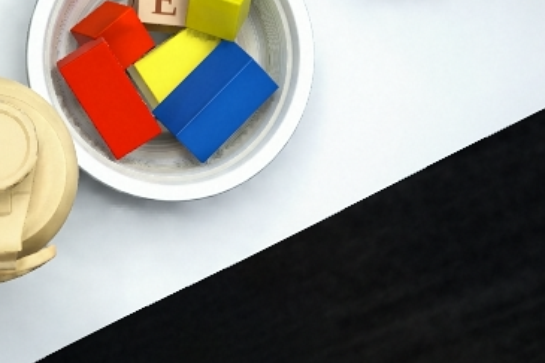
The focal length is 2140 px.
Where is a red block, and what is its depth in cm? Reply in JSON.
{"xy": [91, 88], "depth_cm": 113.5}
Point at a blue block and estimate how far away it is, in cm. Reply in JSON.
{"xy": [188, 118], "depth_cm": 114.2}
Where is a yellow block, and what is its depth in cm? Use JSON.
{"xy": [224, 6], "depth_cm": 114.3}
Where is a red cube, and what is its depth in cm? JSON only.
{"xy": [132, 38], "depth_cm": 115.8}
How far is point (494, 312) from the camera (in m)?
2.034
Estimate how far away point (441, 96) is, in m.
1.228
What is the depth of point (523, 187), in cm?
204.4
